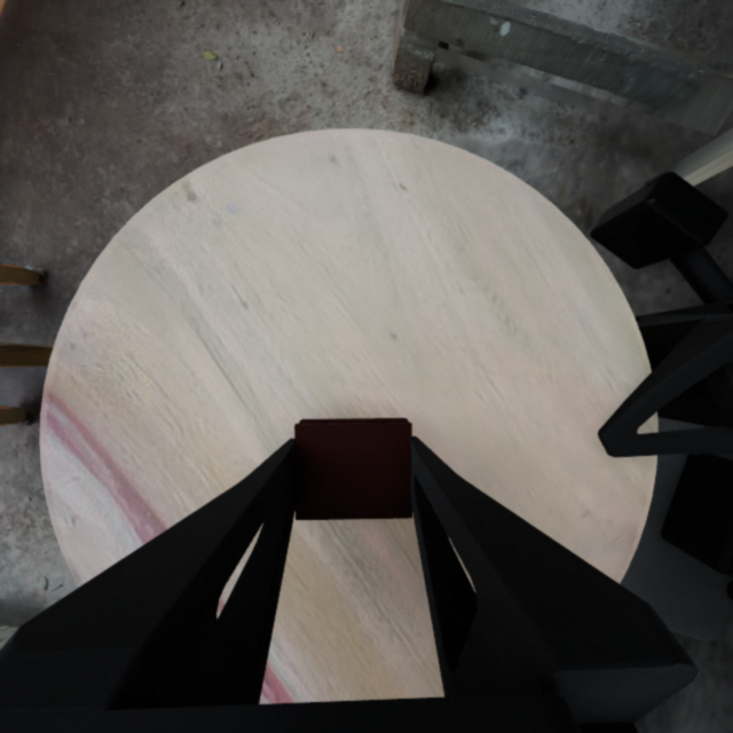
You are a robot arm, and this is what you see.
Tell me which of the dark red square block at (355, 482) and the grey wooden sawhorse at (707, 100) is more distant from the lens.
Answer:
the grey wooden sawhorse
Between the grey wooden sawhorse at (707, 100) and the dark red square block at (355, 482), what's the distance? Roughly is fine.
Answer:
0.90 metres
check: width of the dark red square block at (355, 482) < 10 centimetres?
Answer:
yep
